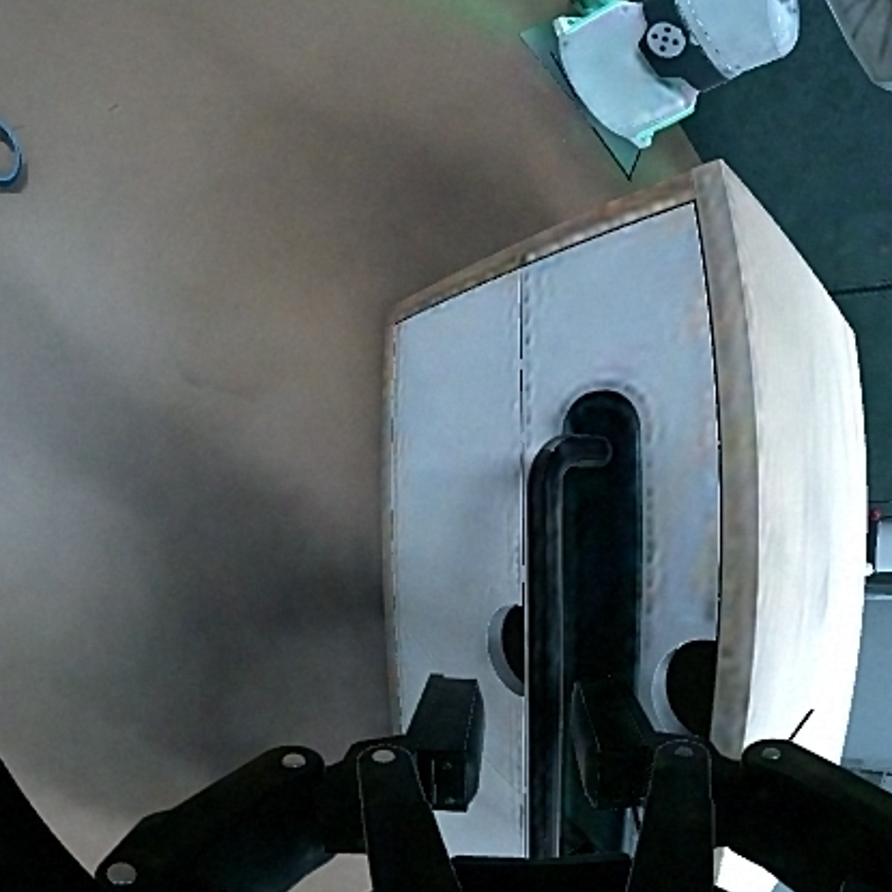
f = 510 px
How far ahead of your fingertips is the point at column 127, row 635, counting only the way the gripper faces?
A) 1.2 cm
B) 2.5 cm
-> B) 2.5 cm
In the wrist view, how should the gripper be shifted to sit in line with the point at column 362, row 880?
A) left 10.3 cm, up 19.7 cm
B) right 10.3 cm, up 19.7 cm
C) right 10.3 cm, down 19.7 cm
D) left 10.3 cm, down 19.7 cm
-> D) left 10.3 cm, down 19.7 cm
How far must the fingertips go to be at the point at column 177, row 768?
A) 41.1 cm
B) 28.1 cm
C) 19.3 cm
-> C) 19.3 cm
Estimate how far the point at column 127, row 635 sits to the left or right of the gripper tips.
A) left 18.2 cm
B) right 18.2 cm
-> A) left 18.2 cm
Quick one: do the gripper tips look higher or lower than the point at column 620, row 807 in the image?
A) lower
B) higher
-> B) higher
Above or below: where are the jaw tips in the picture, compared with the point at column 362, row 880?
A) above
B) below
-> A) above
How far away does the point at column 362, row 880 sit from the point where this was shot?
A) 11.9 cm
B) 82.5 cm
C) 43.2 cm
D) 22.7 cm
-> D) 22.7 cm
